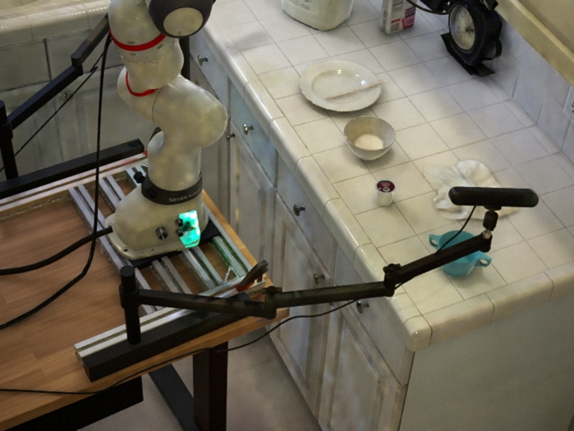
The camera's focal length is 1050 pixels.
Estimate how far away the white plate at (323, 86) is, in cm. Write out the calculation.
Actual span: about 21.3 cm
Opposite edges: (299, 85), (381, 85)
Span in pixels = 381 - 299 = 82 px
Distance from the camera = focal length * actual span / span in pixels = 1050 * 21.3 / 82 = 272.7 cm
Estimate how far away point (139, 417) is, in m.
3.058
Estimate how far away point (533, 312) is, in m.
2.379
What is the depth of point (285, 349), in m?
3.078
